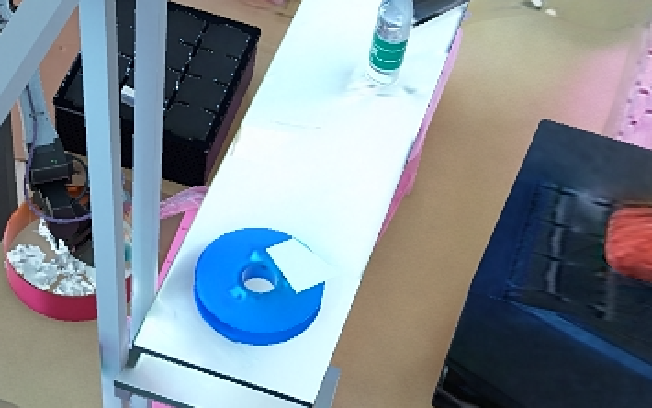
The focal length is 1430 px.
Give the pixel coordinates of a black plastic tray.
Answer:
[179,54]

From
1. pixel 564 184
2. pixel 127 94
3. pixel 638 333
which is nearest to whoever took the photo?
pixel 638 333

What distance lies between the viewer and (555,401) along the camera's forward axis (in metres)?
2.618

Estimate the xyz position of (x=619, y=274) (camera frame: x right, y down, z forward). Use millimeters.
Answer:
(515, 124, 2509)

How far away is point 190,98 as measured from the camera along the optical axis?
299.5cm

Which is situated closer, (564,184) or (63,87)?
(564,184)

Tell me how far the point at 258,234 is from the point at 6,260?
68.6 cm

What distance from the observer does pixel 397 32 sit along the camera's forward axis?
8.207 feet

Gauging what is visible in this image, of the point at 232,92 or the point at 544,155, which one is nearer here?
the point at 544,155

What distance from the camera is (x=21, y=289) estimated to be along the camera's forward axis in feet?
9.041

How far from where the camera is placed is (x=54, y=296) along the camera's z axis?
2713mm

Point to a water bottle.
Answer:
(386,67)

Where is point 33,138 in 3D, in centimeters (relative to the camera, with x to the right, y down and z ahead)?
(-53.9, -12.0, 265.0)

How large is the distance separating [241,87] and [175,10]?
22.5cm

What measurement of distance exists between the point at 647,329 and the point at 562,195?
0.311m

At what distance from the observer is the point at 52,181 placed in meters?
2.700

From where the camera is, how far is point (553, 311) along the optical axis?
2439 mm

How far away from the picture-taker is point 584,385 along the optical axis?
2.559 m
